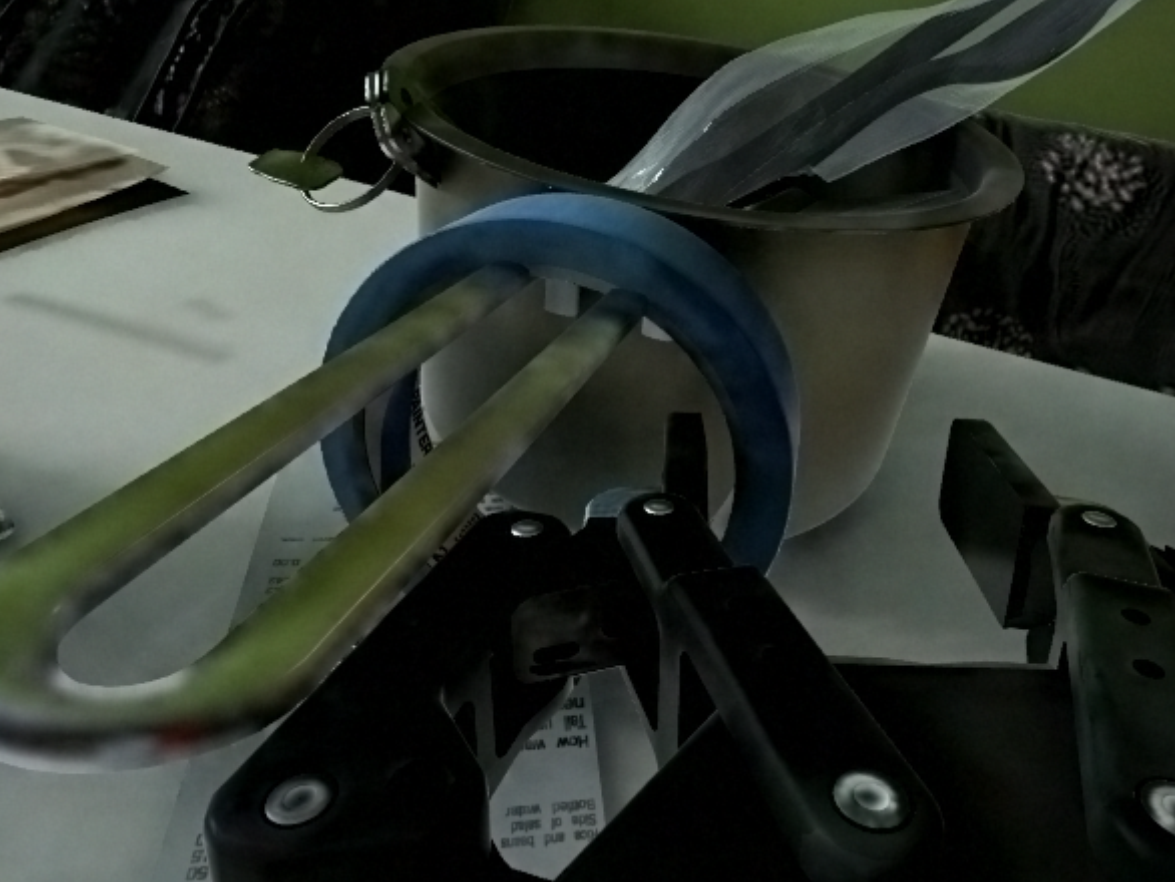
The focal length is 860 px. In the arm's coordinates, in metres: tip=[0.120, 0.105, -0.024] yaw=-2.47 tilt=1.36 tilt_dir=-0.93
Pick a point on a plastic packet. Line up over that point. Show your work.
Plastic packet: at (815, 121)
Spot straight below the gripper: (755, 673)
Offset right in the picture: about 0.006 m
Offset up in the picture: about 0.119 m
Picture right, in the arm's axes = (cos(yaw), sin(yaw)) = (cos(-2.47), sin(-2.47)) = (-0.783, -0.622)
Picture up, in the arm's axes = (-sin(yaw), cos(yaw)) = (0.622, -0.783)
Move = offset right * picture right + offset up * picture up = 0.006 * (-0.783, -0.622) + 0.119 * (0.622, -0.783) = (0.069, -0.097) m
Target = tip + move = (0.120, 0.105) + (0.069, -0.097) = (0.189, 0.008) m
Length of the move = sqrt(0.069^2 + (-0.097)^2) = 0.119 m
Lined up already (within 0.02 m)? 0.119 >= 0.02, so no
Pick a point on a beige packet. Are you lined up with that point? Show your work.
Beige packet: at (49, 179)
Spot straight below the gripper: (755, 673)
Offset right in the picture: about -0.293 m
Offset up in the picture: about 0.207 m
Picture right, in the arm's axes = (cos(yaw), sin(yaw)) = (cos(-2.47), sin(-2.47)) = (-0.783, -0.622)
Picture up, in the arm's axes = (-sin(yaw), cos(yaw)) = (0.622, -0.783)
Move = offset right * picture right + offset up * picture up = -0.293 * (-0.783, -0.622) + 0.207 * (0.622, -0.783) = (0.358, 0.020) m
Target = tip + move = (0.120, 0.105) + (0.358, 0.020) = (0.478, 0.125) m
Length of the move = sqrt(0.358^2 + 0.020^2) = 0.359 m
Lined up (within 0.02 m)? 0.359 >= 0.02, so no
